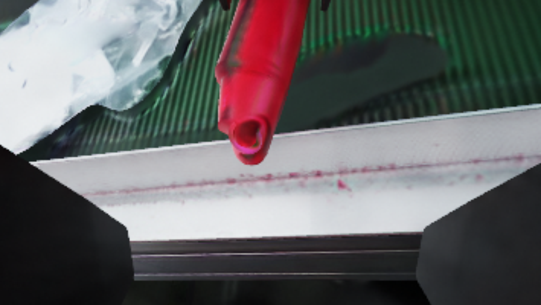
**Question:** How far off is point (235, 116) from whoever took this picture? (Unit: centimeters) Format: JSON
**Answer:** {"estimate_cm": 15.8}

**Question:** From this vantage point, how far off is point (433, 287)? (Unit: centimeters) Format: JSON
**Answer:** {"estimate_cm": 7.2}

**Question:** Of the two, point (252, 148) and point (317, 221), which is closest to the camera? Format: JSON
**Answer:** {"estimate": "point (252, 148)"}

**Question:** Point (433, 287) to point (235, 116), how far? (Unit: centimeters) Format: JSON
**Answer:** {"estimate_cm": 10.4}

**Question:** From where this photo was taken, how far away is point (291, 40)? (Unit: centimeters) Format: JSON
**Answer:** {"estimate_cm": 17.5}

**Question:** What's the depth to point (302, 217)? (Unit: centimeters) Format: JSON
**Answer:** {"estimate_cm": 21.8}

